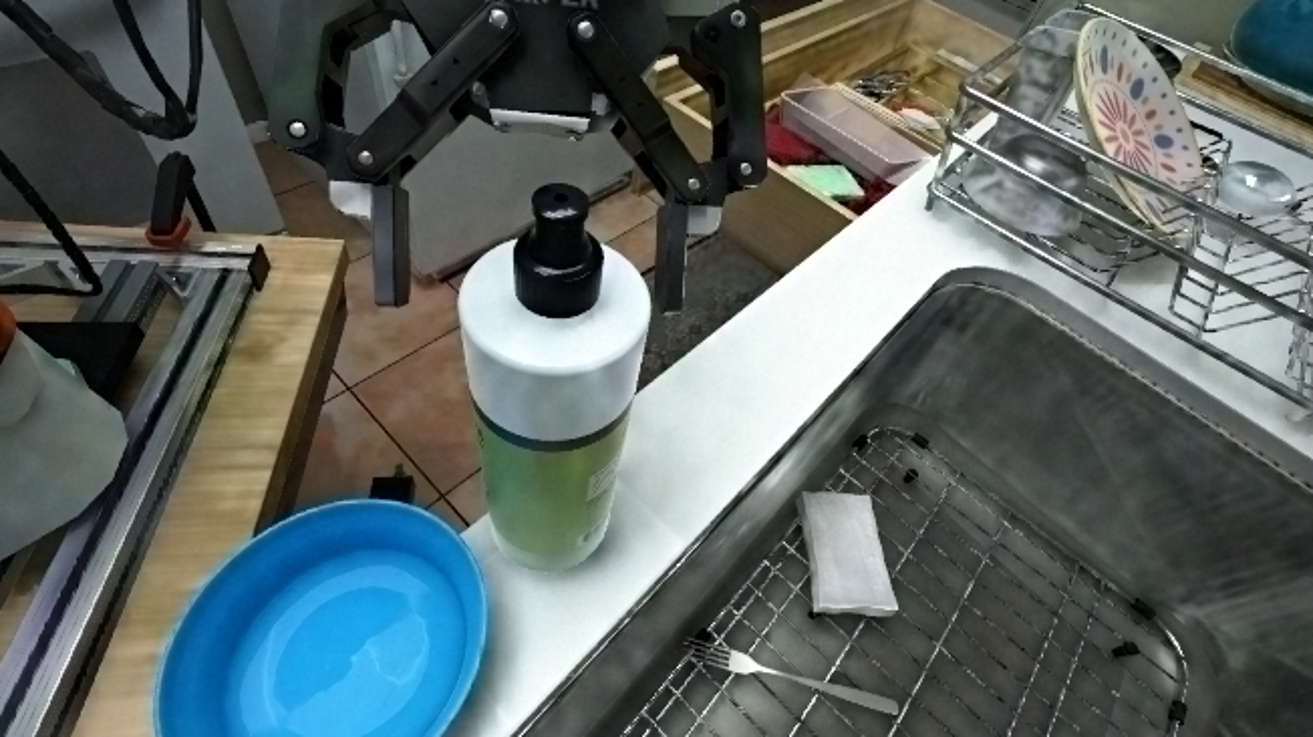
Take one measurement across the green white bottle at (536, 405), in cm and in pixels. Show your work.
Physical size ≈ 5.7 cm
Edges: (471, 405), (631, 405)
Size in the image = 631 - 471 = 160 px
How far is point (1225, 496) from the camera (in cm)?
51.2
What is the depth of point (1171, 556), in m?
0.57
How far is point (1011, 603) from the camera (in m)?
0.61
